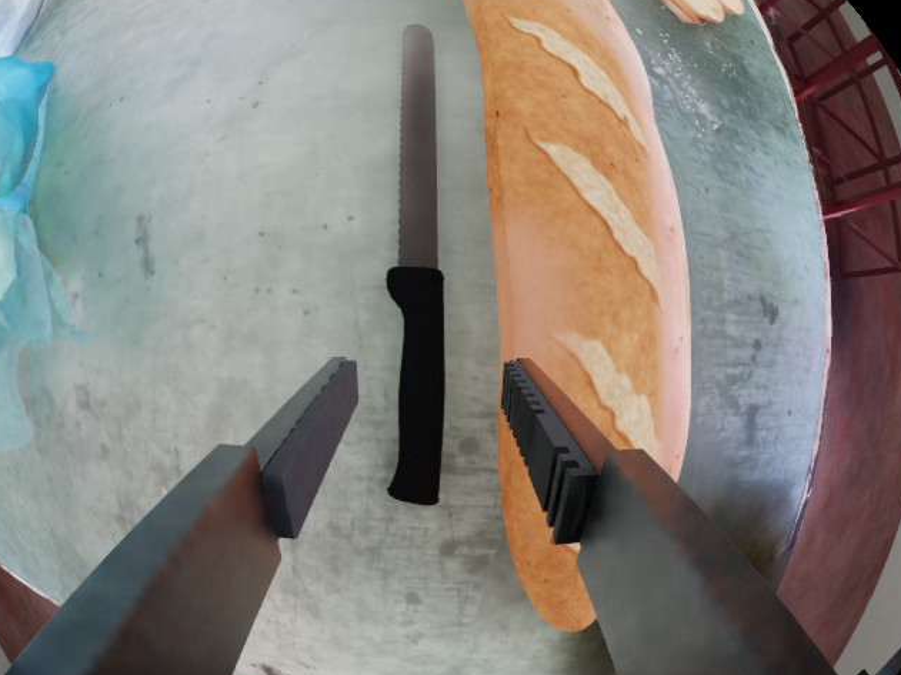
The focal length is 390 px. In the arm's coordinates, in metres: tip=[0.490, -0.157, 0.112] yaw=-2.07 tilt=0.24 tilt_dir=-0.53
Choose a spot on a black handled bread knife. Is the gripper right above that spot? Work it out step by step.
Black handled bread knife: at (421, 263)
Going straight down, the gripper lands at: (429, 364)
Offset right in the picture ≈ -0.004 m
Offset up in the picture ≈ 0.050 m
Picture right, in the arm's axes = (cos(yaw), sin(yaw)) = (cos(-2.07), sin(-2.07)) = (-0.479, -0.878)
Picture up, in the arm's axes = (-sin(yaw), cos(yaw)) = (0.878, -0.479)
Move = offset right × picture right + offset up × picture up = -0.004 × (-0.479, -0.878) + 0.050 × (0.878, -0.479) = (0.046, -0.020) m
New position = tip + move = (0.490, -0.157) + (0.046, -0.020) = (0.536, -0.177) m
Distance to move = √(0.046² + (-0.020)²) = 0.050 m
Lined up (within 0.02 m)? 0.050 ≥ 0.02, so no
